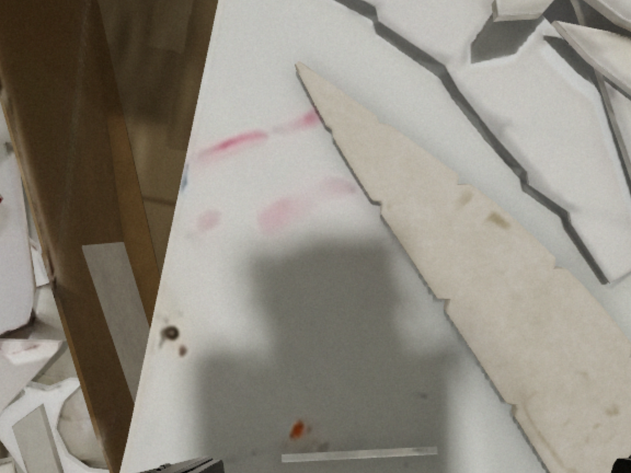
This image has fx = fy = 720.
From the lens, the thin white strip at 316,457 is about 32.4 cm away.
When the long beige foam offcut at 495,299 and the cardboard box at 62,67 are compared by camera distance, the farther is the cardboard box.
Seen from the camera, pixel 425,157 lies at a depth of 31.4 cm.
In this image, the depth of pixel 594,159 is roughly 30.5 cm.
